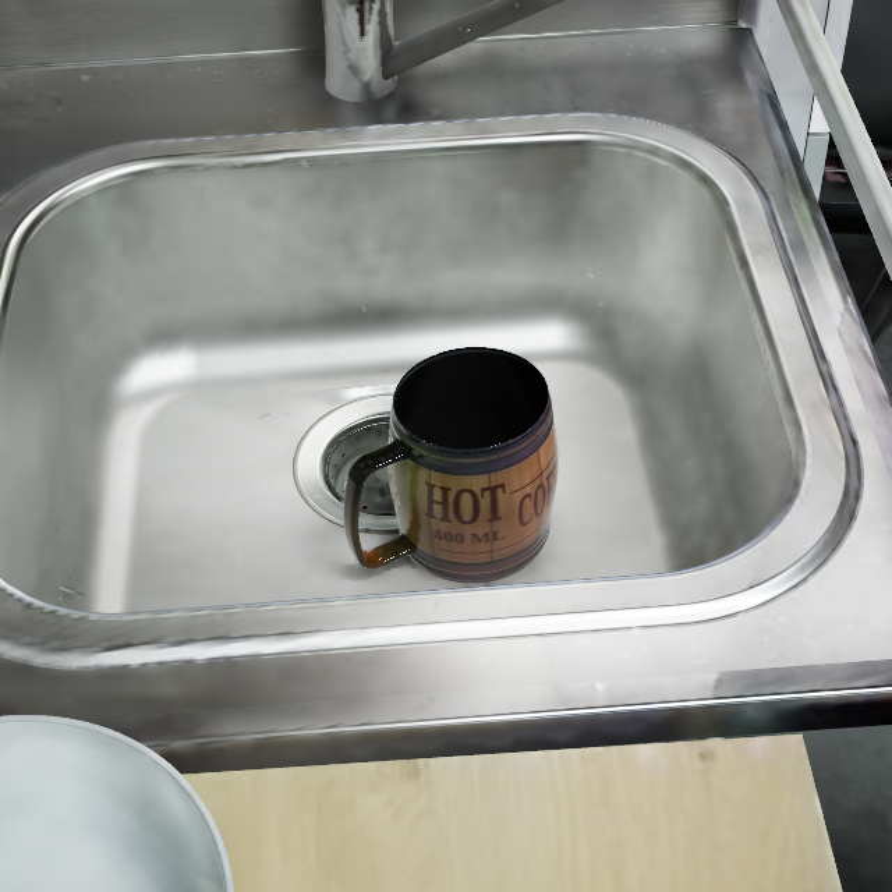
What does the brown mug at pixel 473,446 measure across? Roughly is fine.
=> 10 cm
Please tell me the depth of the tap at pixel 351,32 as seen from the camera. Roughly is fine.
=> 96 cm
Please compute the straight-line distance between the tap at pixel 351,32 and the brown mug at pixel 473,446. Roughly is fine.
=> 26 cm
